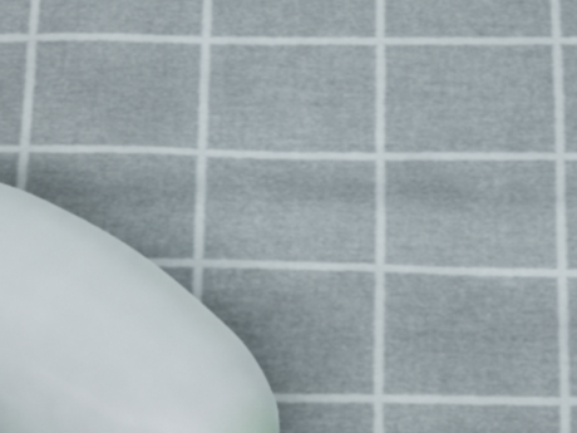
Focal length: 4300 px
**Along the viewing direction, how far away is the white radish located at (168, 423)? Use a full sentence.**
In camera coordinates, the white radish located at (168, 423) has a depth of 40.6 inches.

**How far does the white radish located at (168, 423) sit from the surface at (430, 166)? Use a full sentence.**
The Euclidean distance from the surface at (430, 166) to the white radish located at (168, 423) measures 5.4 inches.

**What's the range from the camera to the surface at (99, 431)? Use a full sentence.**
The surface at (99, 431) has a depth from the camera of 40.7 inches.

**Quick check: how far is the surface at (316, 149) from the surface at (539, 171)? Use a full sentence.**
The estimated distance from the surface at (539, 171) to the surface at (316, 149) is 2.3 inches.

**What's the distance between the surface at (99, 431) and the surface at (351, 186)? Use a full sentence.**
A string stretched from the surface at (99, 431) to the surface at (351, 186) would measure 5.0 inches.

